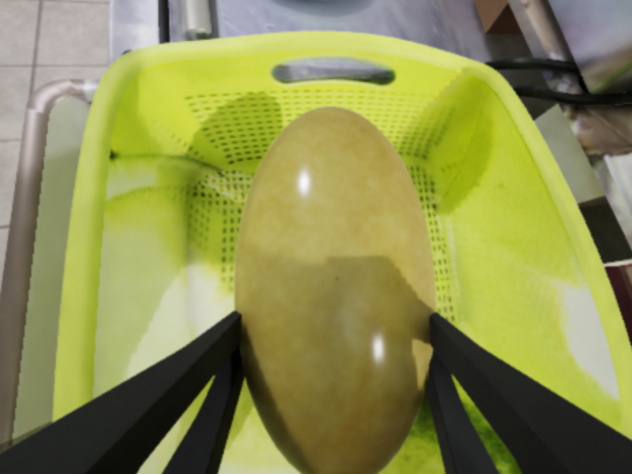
Question: Let me know the depth of the black power cord @ [553, 64]. Report lengths in centimeters.
Answer: 16.1 cm

Question: Let me know the depth of point [434, 67]. Report lengths in centimeters.
Answer: 16.3 cm

Question: Let me know the depth of point [537, 282]. Report lengths in centimeters.
Answer: 16.0 cm

Question: Let me know the depth of point [594, 226]. Report lengths in centimeters.
Answer: 25.4 cm

Question: Let me know the depth of point [159, 351]. Report lengths in centimeters.
Answer: 18.0 cm

